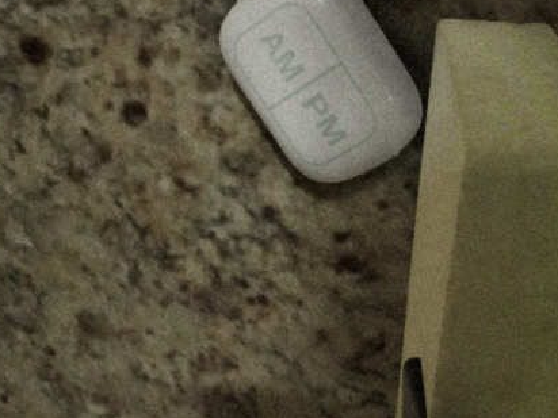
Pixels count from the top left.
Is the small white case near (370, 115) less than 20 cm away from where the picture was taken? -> no
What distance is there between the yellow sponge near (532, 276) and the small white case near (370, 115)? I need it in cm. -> approx. 13.2 cm
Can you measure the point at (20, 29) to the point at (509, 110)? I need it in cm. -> approx. 23.1 cm
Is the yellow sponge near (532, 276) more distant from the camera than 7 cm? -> yes
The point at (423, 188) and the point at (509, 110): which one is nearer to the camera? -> the point at (509, 110)
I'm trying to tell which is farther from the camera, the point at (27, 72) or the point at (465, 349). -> the point at (27, 72)
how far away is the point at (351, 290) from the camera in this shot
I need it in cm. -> approx. 30.7 cm
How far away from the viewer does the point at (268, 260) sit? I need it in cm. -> approx. 31.7 cm
